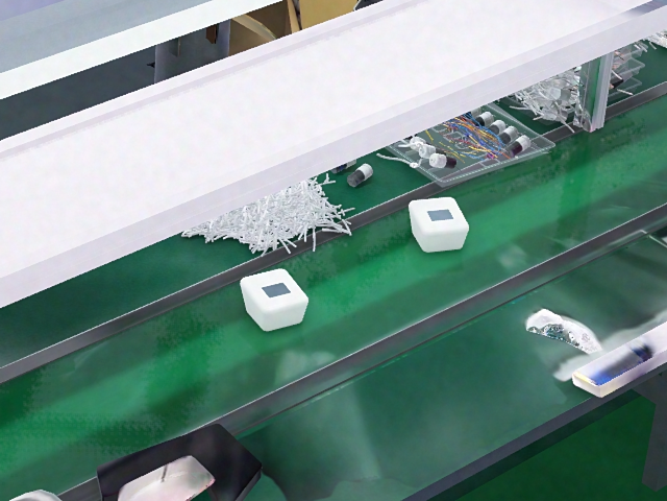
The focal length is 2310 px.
sensor-to-cylinder at (352, 181) distance: 4.6 m
camera-to-white rounded cube at (265, 295) distance: 4.1 m
distance between pixel (403, 308) and the cylinder at (352, 181): 0.4 m
depth of the aluminium post at (593, 116): 4.8 m
